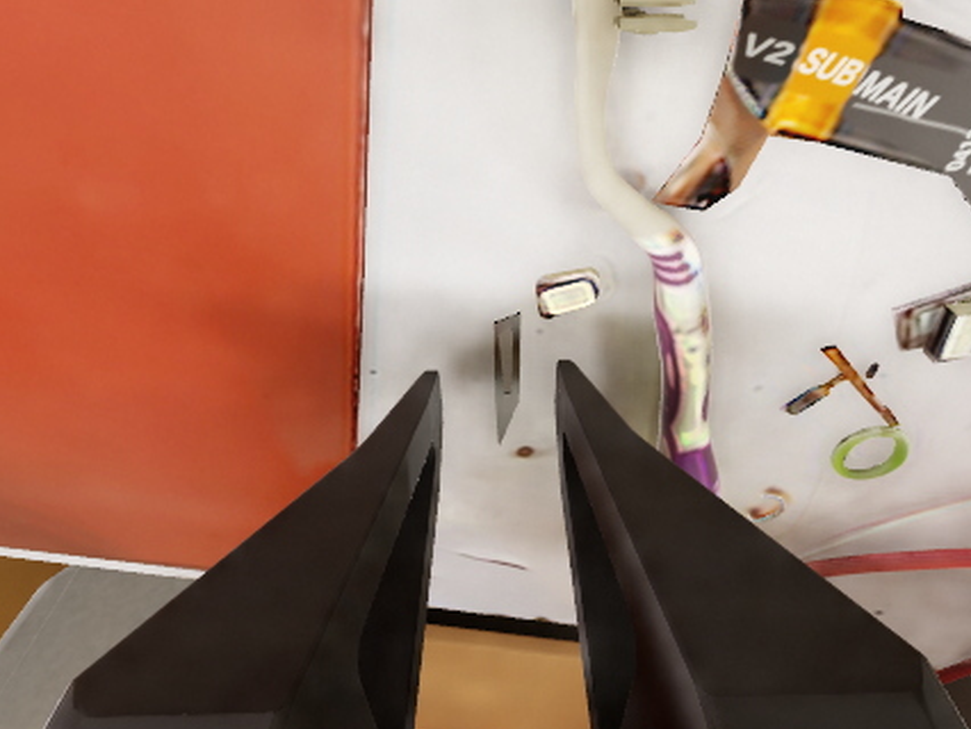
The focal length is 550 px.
[request] Does the ray from the fingers go within 1.4 in of point (308, 146)? Return a boolean.
[reply] False
[request] What forward advance puts the fingertips level with the small thin scalpel blade? Tell me briefly.
[reply] About 0.3 in.
[request] remaining TCP advance to point (78, 365)? Tell me briefly.
[reply] 0.4 in along the approach axis.
[request] What advance is still needed to bring the fingertips level with point (308, 146)? Tell me briefly.
[reply] Looks like 0.3 in.
